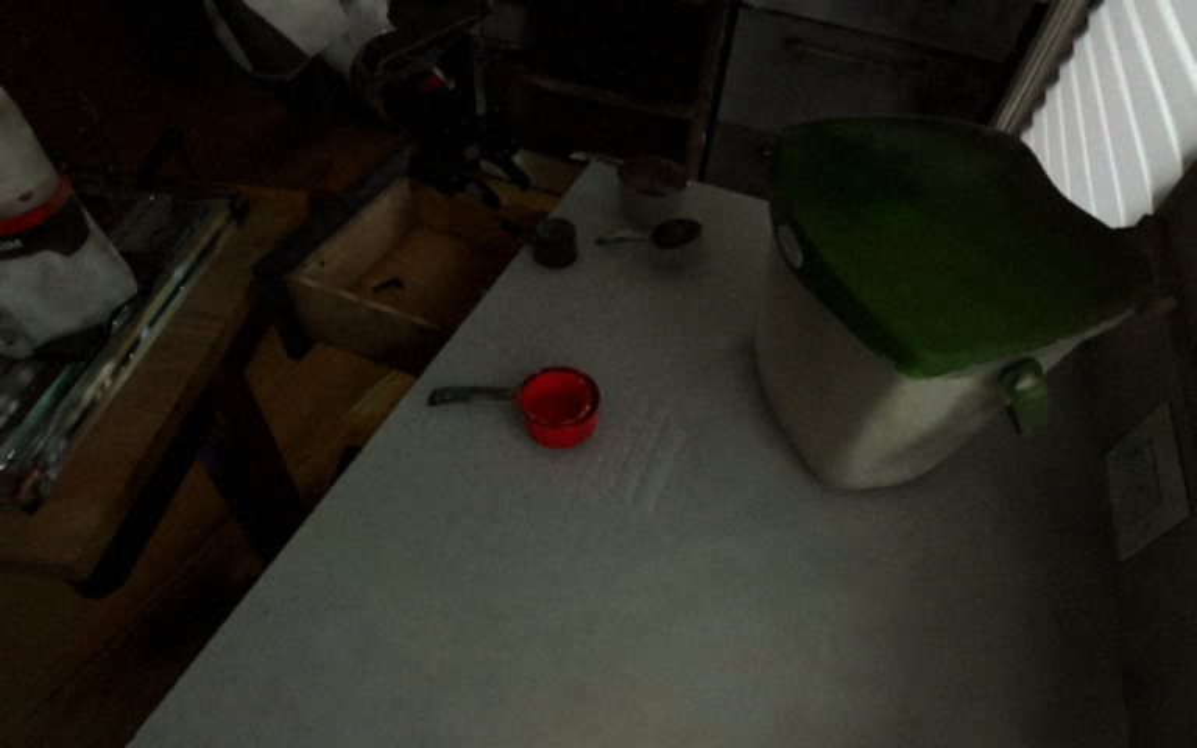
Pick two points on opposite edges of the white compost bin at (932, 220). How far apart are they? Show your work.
Real size ≈ 26.3 cm
Edges: (967, 121), (967, 439)
Size in pixels = 439 - 121 = 318 px
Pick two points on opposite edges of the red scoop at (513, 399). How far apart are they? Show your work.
Real size ≈ 13.5 cm
Edges: (438, 399), (590, 399)
Size in pixels = 590 - 438 = 152 px
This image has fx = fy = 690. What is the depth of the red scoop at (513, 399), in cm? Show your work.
Depth = focal length * real size / size in pixels = 690 * 13.5 / 152 = 61.3 cm
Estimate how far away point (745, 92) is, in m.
1.92
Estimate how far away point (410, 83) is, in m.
0.77
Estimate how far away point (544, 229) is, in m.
0.77
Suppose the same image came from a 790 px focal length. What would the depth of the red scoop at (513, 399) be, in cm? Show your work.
Depth = focal length * real size / size in pixels = 790 * 13.5 / 152 = 70.2 cm
